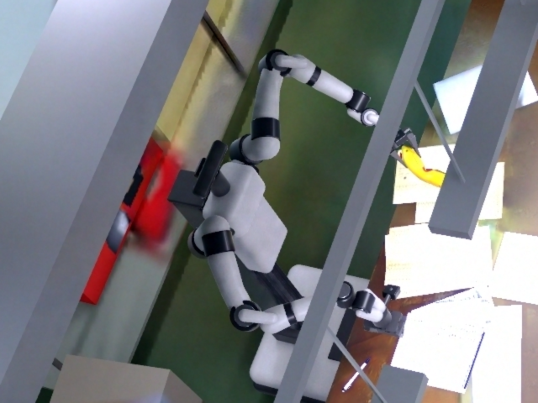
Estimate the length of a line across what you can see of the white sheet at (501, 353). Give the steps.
Real size ≈ 12.1 cm
Edge pixels: (479, 353), (521, 354)
Size in pixels = sqrt((521 - 479)^2 + (354 - 353)^2) = 42 px
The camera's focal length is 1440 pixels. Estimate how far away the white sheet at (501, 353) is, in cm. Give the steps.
Depth = focal length * real size / size in pixels = 1440 * 12.1 / 42 = 414.9 cm
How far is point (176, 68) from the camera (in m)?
3.64
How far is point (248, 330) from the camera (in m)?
4.08
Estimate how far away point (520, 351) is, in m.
4.16
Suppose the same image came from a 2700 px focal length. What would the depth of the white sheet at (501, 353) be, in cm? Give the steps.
Depth = focal length * real size / size in pixels = 2700 * 12.1 / 42 = 777.9 cm
